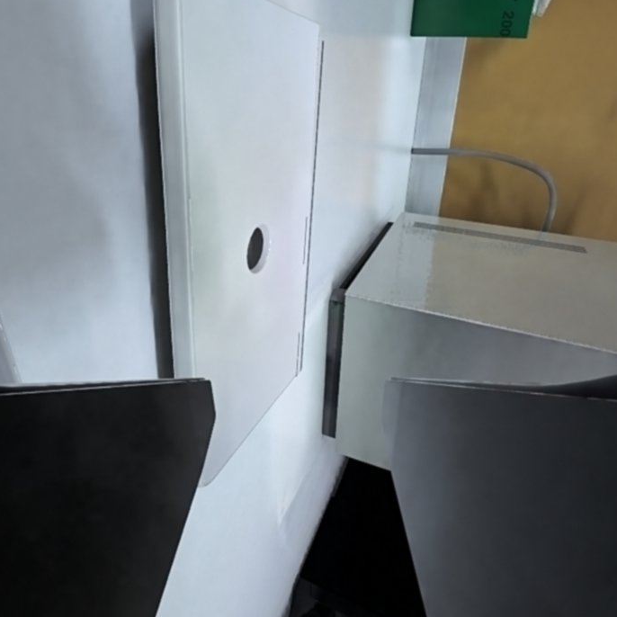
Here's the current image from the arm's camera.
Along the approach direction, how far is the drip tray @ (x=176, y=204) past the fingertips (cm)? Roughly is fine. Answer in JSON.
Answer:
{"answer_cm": 5}
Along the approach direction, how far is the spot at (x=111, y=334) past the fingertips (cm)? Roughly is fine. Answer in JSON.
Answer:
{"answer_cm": 4}
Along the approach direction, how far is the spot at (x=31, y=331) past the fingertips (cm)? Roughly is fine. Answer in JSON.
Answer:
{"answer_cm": 2}
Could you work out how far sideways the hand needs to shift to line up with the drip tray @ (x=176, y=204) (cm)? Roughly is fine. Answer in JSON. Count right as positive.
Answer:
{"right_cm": -4}
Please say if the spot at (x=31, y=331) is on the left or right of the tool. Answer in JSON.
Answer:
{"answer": "left"}
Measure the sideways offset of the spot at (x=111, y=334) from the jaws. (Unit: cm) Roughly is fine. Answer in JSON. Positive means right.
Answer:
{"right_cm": -6}
